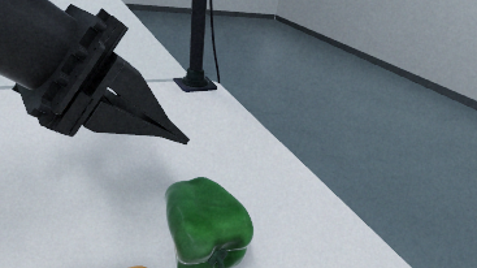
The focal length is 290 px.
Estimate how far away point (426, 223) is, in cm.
156.7
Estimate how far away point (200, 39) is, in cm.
53.3
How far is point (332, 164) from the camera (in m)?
1.894
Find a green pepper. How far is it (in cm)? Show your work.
Location: (222, 224)
Opposite edges: (171, 235), (250, 218)
Apparent span = sqrt((250 - 171)^2 + (235 - 218)^2) = 81 px
Real span: about 6.4 cm
Distance from the camera = focal length * real span / apparent span = 290 * 6.4 / 81 = 22.9 cm
